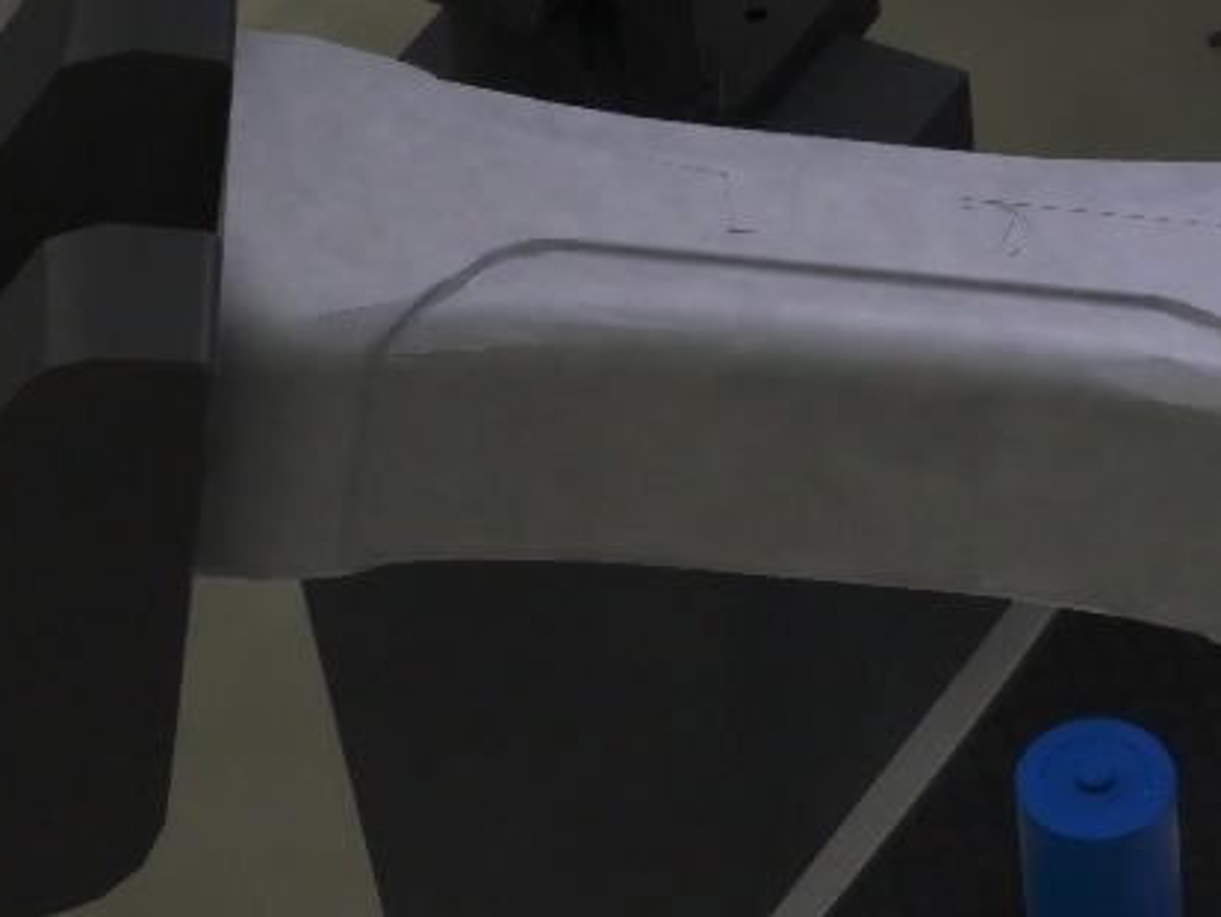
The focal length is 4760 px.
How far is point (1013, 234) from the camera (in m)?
0.671
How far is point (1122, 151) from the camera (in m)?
2.290
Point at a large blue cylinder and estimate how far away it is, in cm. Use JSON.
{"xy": [1128, 832], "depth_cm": 97.8}
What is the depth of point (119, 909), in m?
2.054
